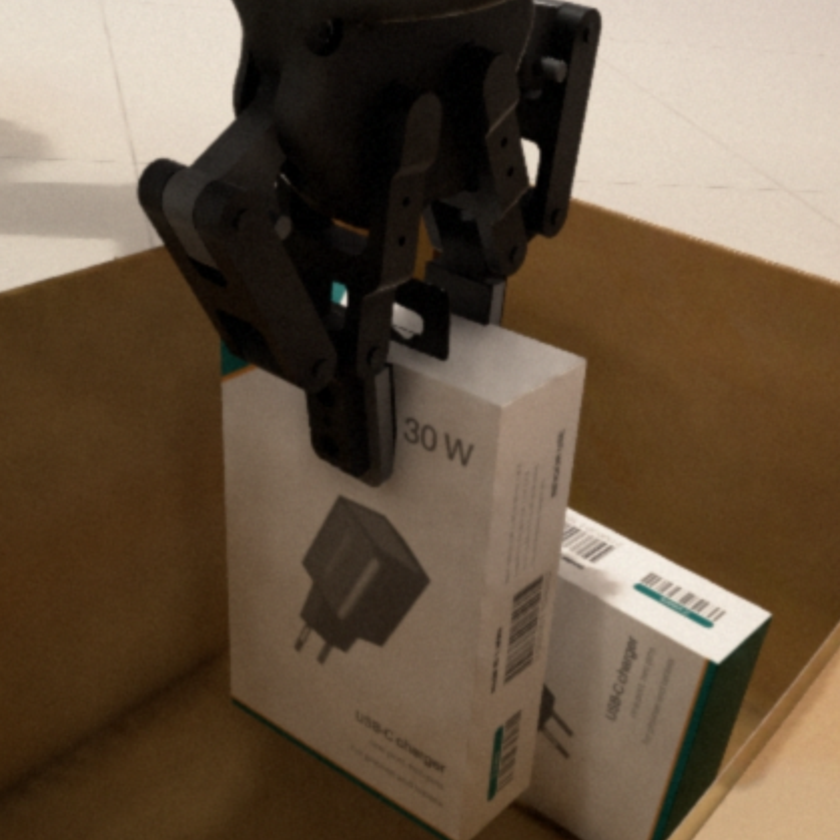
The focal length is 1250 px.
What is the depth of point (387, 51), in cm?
26.0
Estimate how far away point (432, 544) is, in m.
0.328
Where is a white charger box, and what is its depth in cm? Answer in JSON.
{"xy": [428, 600], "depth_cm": 33.8}
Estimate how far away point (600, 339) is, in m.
0.489
